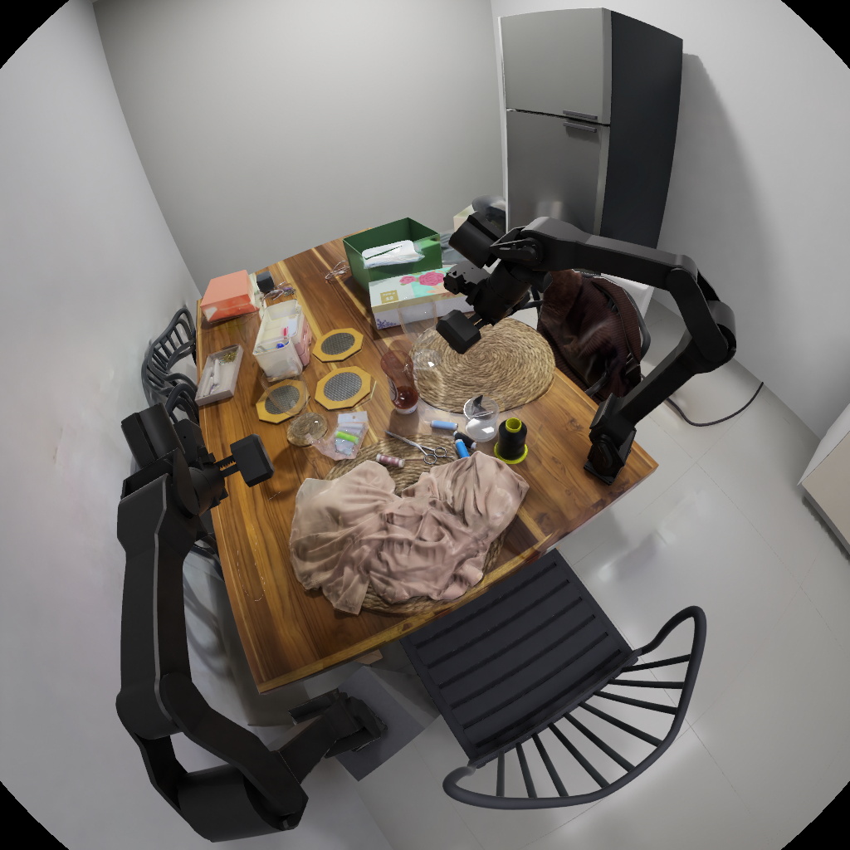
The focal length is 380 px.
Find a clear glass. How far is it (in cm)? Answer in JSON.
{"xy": [418, 312], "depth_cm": 85.0}
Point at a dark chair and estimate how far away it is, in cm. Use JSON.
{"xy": [517, 640], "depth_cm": 76.0}
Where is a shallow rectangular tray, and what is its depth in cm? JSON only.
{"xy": [232, 369], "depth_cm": 99.9}
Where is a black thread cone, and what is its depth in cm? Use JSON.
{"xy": [512, 427], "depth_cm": 69.3}
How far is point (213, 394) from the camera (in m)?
0.913
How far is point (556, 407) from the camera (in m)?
0.781
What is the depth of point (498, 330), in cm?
95.3
